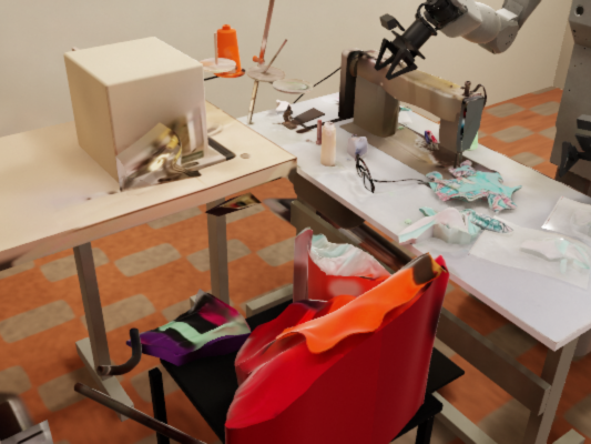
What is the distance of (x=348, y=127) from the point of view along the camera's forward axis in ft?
6.852

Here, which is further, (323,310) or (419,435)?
(419,435)

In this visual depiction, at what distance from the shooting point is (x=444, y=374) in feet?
7.113

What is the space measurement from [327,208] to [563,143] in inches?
25.67

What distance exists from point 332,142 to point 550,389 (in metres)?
0.818

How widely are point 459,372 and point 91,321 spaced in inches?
44.58

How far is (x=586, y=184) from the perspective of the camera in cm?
216.5

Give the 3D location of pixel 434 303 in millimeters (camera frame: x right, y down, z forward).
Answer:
(278, 163, 1387)

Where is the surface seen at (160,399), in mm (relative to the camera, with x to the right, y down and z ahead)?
(-332, 434, 1712)

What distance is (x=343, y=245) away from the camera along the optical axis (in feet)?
5.400

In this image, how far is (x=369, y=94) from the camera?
2006 mm

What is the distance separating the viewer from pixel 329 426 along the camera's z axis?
1.249 metres

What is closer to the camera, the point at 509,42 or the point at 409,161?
the point at 409,161

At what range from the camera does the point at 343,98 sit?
82.49 inches

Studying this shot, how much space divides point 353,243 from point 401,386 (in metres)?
0.791

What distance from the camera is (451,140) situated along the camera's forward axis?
5.867ft
